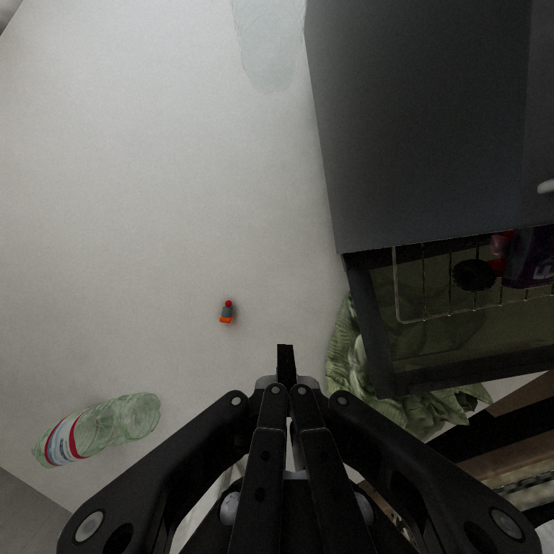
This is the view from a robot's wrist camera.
the oven wire rack at [550, 293] to pixel [434, 367] dist:
12.2 cm
direct distance pixel [327, 419]–pixel [415, 178]:
11.5 cm
foreground pick, pixel [486, 369] vs the oven wire rack at [550, 293]:
the oven wire rack at [550, 293]
